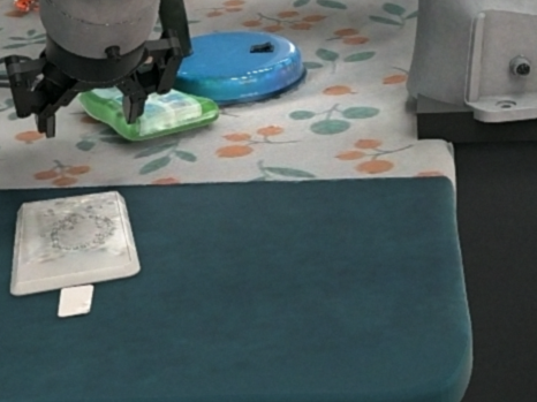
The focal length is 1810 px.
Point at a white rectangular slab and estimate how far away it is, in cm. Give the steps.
Position in the image: (104, 250)
Edges: (12, 263), (135, 247)
Size in pixels = √((135 - 12)² + (263 - 247)²) = 124 px
True size ≈ 9.1 cm
Distance from the camera = focal length · true size / size in pixels = 1810 · 9.1 / 124 = 132.8 cm
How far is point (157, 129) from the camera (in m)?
1.538
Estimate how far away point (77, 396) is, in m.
1.146
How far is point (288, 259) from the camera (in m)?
1.303
